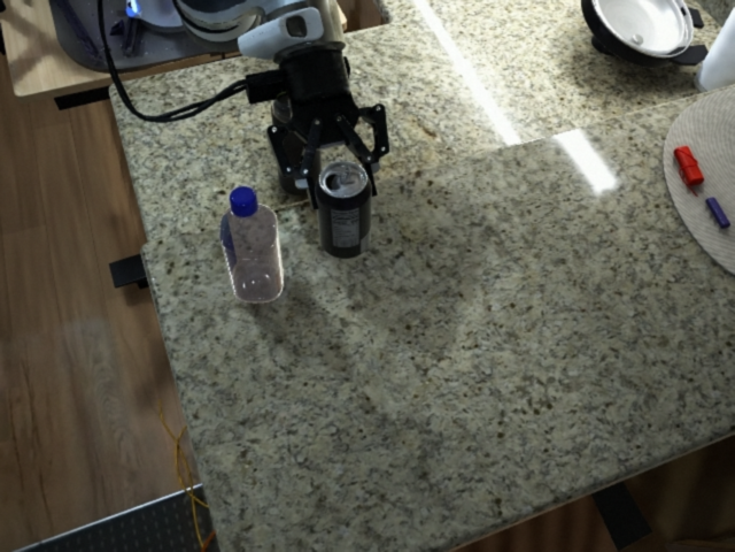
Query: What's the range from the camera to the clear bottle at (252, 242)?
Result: 75.2 centimeters
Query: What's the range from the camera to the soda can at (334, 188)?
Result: 76.8 centimeters
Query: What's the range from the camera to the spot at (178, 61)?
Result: 135.1 centimeters
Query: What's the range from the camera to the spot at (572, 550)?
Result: 103.4 centimeters
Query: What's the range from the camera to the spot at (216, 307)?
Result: 85.6 centimeters
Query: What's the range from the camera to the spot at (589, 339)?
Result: 85.2 centimeters
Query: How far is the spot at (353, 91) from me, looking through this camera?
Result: 125.0 centimeters
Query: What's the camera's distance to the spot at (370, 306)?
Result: 86.6 centimeters
